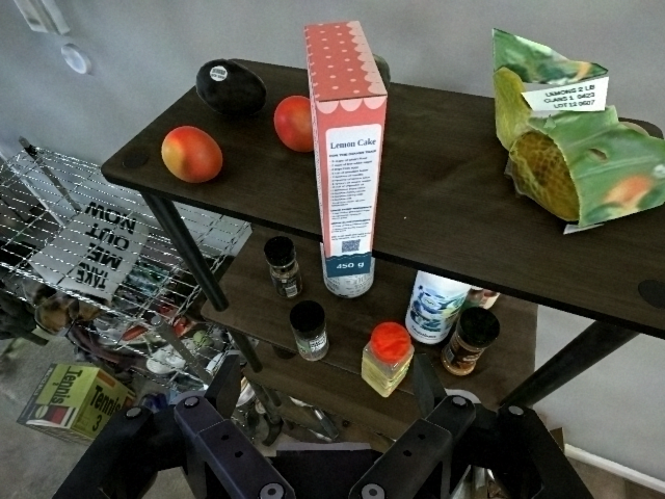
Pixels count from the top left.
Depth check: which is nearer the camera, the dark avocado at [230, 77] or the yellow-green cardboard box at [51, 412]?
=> dark avocado
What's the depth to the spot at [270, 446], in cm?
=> 150.2
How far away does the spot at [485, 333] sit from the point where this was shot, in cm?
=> 50.1
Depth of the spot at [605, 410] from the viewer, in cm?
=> 113.5
